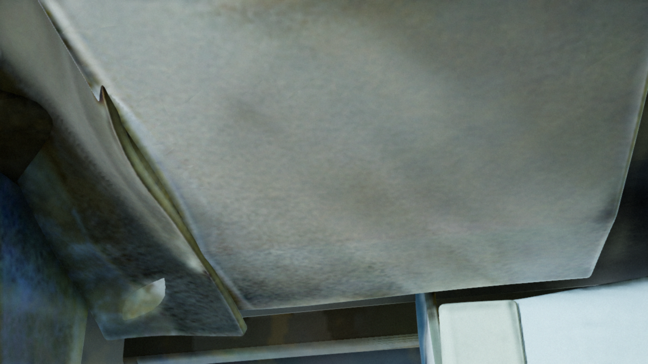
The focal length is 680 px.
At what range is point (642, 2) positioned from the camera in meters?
0.08

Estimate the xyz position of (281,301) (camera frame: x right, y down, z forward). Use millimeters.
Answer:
(-9, 25, 143)

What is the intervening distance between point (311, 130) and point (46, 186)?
0.195 feet

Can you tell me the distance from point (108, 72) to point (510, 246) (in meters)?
0.07

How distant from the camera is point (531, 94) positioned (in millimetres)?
93

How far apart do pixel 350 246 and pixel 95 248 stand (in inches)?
2.03

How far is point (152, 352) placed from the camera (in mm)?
221

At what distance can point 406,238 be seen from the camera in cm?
12.0

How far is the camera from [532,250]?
0.411 feet

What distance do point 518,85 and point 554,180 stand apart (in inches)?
0.87

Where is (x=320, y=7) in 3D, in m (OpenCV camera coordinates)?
(0.000, -0.021, 0.083)

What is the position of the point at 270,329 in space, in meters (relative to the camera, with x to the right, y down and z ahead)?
(-0.017, 0.047, 0.217)

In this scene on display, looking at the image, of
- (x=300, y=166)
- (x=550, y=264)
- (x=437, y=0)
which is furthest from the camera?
(x=550, y=264)

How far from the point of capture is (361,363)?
24.2 centimetres

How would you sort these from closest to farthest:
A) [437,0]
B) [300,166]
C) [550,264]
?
1. [437,0]
2. [300,166]
3. [550,264]

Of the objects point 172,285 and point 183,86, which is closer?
point 183,86

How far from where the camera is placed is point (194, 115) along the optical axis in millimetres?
97

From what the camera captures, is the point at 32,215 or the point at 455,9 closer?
the point at 455,9

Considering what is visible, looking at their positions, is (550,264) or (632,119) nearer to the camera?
(632,119)

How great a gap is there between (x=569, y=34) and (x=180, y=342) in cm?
17.1

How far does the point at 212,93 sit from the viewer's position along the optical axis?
0.309ft

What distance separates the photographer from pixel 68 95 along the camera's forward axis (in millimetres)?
105

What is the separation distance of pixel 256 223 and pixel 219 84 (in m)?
0.03
